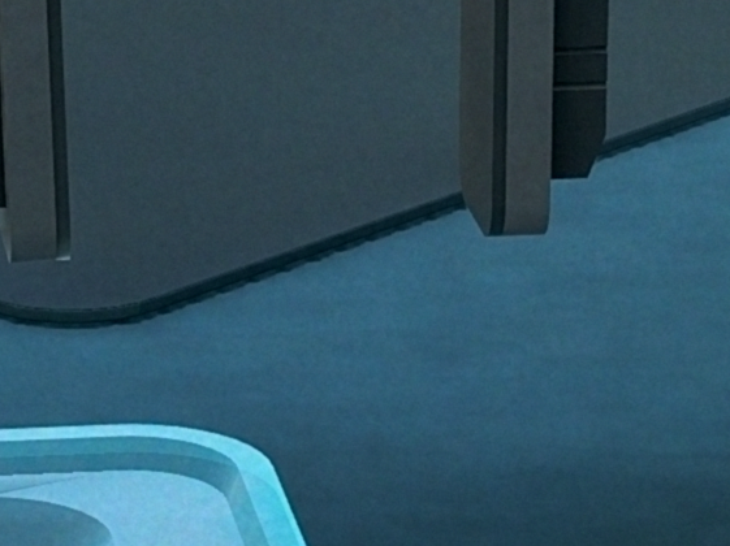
Query: Could you figure out which of the spot at x=90, y=72 and the spot at x=437, y=455 is farther away?
Result: the spot at x=90, y=72
Query: Could you figure out which of the spot at x=449, y=22 and the spot at x=31, y=147 is farther away?
Result: the spot at x=449, y=22
Query: Could you figure out which of the spot at x=12, y=34 and the spot at x=610, y=269 is farther away?
Result: the spot at x=610, y=269
Query: What's the camera depth reading for the spot at x=728, y=190? A rough figure will do. Say it as you would aloud.
Result: eighty centimetres
